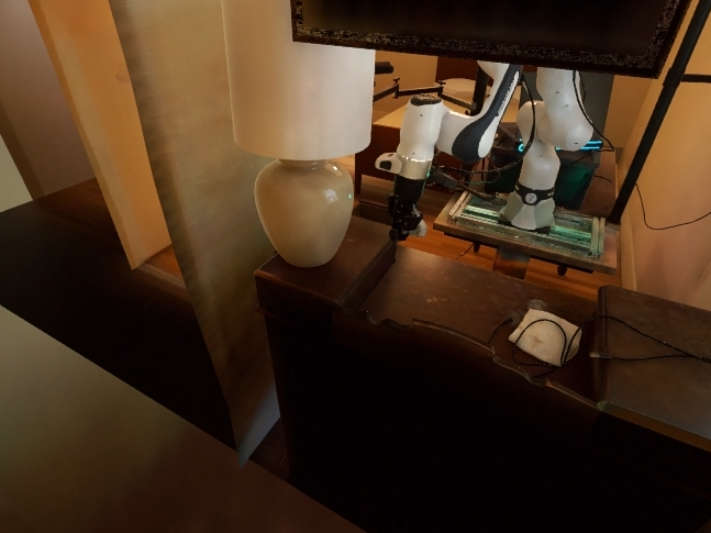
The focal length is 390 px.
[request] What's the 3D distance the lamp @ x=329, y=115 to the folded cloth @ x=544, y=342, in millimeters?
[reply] 700 mm
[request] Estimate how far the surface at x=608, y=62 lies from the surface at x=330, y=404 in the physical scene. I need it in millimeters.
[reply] 1003 mm
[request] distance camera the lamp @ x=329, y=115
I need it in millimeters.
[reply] 703 mm
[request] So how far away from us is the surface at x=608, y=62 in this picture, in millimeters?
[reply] 415 mm
